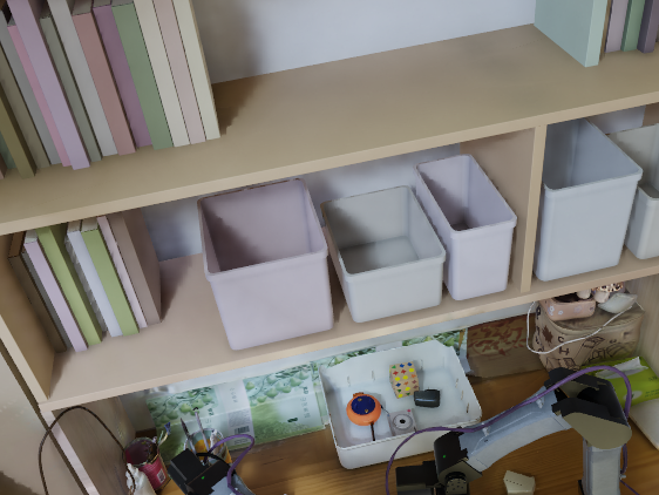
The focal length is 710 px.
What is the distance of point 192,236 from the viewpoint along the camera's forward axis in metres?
1.37

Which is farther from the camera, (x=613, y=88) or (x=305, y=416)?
(x=305, y=416)

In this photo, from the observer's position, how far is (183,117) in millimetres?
1013

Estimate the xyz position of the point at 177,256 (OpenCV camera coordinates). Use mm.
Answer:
(-298, 18, 1388)

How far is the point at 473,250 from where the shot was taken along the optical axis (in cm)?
113.7

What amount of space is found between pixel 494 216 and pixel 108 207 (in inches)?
24.93

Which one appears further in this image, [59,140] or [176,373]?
[176,373]

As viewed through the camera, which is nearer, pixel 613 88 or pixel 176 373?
pixel 613 88

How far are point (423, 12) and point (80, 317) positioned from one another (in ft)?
2.52

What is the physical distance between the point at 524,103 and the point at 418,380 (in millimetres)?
789

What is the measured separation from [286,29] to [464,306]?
1.785 ft

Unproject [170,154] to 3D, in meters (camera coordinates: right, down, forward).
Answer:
(-0.228, -0.133, 1.021)

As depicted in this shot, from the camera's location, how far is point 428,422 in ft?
5.19

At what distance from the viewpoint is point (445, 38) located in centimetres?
123.7

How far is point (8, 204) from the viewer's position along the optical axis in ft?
3.15

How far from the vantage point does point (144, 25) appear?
927 mm

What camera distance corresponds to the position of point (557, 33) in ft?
3.81

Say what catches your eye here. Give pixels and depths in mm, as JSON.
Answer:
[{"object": "book", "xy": [119, 297], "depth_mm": 1171}, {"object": "storage box", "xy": [374, 265], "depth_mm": 1297}]
